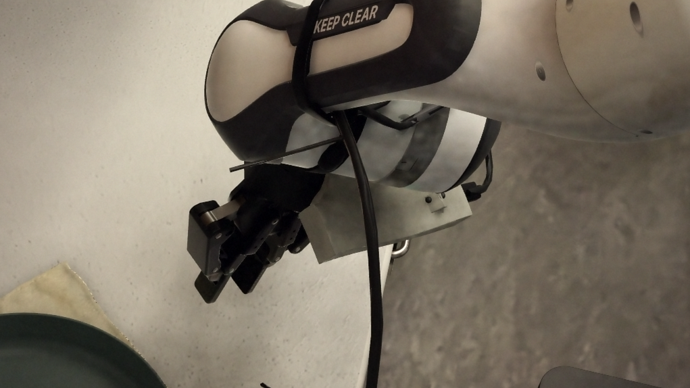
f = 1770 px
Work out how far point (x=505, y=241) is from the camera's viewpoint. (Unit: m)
2.49 meters
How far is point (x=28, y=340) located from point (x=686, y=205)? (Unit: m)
1.42 meters
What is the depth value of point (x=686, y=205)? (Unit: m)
2.56 meters
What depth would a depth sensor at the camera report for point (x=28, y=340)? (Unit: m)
1.35 meters
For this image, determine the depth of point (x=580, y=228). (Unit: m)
2.52 meters
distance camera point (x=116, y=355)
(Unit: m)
1.33 meters
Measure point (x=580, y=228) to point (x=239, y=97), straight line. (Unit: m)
1.54 meters
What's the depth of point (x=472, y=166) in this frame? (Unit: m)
1.09 meters
